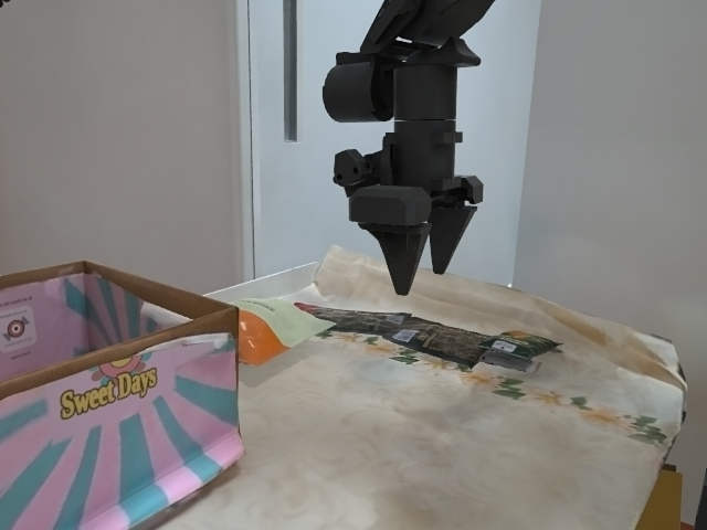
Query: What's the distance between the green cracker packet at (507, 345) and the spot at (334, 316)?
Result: 7.4 inches.
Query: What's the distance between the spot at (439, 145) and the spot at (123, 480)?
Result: 14.1 inches.
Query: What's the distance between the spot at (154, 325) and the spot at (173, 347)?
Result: 3.1 inches.
